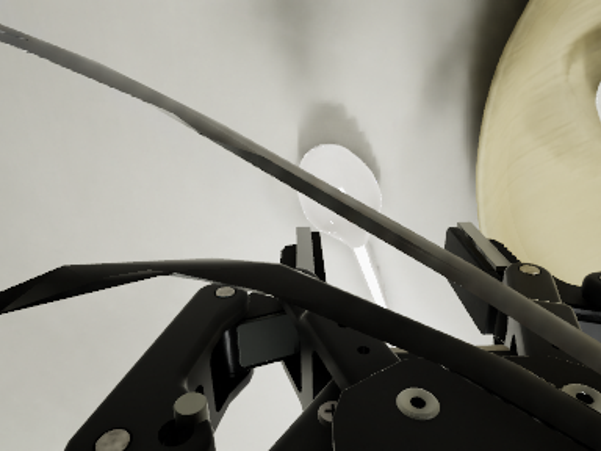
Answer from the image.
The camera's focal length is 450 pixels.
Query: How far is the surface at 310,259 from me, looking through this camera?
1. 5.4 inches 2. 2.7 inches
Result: 1. 5.4 inches
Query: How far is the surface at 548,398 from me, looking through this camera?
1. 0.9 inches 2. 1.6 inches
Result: 2. 1.6 inches
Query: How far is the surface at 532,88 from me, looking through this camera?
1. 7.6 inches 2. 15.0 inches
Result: 1. 7.6 inches
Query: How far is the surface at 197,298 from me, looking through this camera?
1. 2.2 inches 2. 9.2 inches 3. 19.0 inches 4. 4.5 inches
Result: 4. 4.5 inches
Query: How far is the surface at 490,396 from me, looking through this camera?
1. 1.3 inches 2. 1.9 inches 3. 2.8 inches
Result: 3. 2.8 inches
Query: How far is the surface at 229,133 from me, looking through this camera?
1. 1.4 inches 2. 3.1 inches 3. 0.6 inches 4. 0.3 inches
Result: 1. 1.4 inches
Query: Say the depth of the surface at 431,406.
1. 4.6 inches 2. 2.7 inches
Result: 2. 2.7 inches
